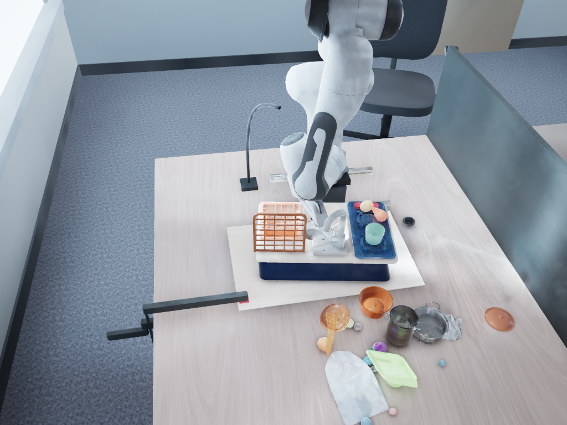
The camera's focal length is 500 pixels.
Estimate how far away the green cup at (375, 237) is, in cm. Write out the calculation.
Actual size ~ 6.3 cm
Opposite edges: (375, 223), (375, 245)
Size in the image = 245 - 223 = 22 px
Depth = focal length * actual size / size in the image = 500 * 6.3 / 22 = 143.2 cm
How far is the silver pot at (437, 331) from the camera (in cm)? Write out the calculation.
Actual size ~ 10.0 cm
Opposite edges: (419, 307), (438, 340)
Size in the image = sqrt((438 - 419)**2 + (340 - 307)**2) = 38 px
Depth = focal length * actual size / size in the image = 500 * 10.0 / 38 = 131.6 cm
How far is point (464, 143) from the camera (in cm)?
175.7
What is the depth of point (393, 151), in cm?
196.9
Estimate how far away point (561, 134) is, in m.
2.092
